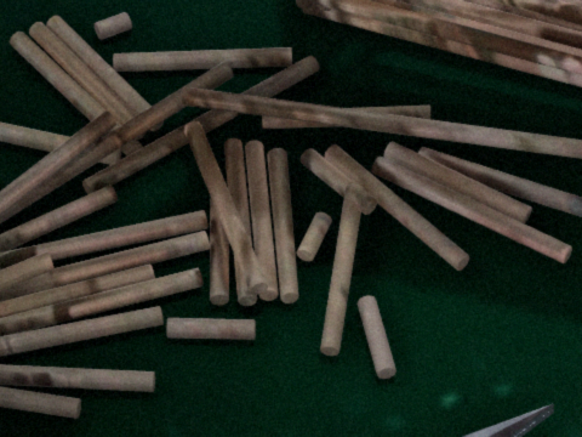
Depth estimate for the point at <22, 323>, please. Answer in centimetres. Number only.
66.6
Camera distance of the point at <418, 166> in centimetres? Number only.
69.0
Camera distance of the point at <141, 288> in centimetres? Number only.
67.1
